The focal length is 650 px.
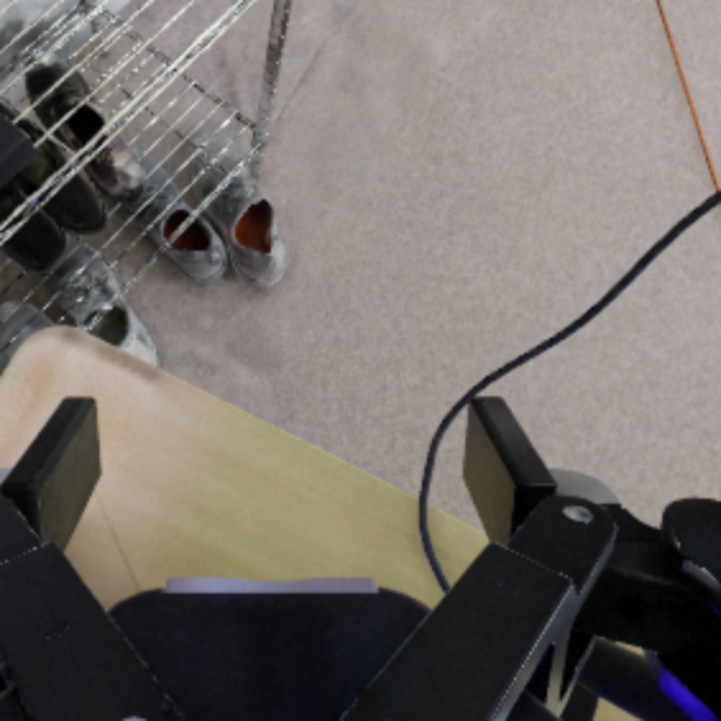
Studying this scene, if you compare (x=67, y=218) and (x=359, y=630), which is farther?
(x=67, y=218)

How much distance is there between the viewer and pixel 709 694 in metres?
0.11

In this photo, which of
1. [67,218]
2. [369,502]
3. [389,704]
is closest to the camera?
[389,704]

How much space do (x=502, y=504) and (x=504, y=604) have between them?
0.142 feet

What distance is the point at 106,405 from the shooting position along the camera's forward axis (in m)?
0.34

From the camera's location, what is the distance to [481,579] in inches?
3.63

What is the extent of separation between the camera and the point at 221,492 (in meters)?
0.35

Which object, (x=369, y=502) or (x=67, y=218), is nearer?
(x=369, y=502)

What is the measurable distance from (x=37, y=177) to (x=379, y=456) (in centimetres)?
72.4

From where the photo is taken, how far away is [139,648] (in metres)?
0.08

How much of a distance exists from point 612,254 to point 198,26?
95.0 centimetres

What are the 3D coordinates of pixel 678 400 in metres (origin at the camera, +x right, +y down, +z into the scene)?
(0.590, 0.055, 1.310)

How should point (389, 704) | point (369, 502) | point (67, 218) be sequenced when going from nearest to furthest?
point (389, 704)
point (369, 502)
point (67, 218)

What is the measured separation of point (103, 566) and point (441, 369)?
3.022 ft

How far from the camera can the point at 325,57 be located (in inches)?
49.26

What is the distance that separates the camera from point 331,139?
48.32 inches

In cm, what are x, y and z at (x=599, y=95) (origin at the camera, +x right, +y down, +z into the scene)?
(50.5, -58.5, 138.3)

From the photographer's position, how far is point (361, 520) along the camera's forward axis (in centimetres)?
36.7

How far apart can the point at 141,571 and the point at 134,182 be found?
2.416 ft

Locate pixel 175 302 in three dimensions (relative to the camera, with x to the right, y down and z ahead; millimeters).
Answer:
(-336, -113, 1114)

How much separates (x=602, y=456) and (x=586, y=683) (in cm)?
97.2

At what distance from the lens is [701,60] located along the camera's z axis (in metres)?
1.46
